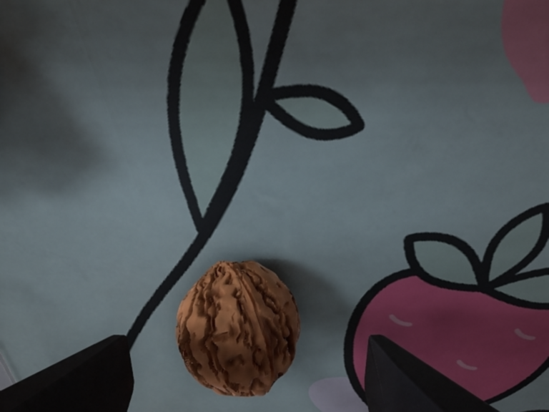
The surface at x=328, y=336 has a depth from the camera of 11 centimeters.
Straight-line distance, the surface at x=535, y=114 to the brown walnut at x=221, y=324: 8 centimeters.
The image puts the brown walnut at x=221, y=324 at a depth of 7 centimeters.
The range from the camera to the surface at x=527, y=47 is 7 centimeters.
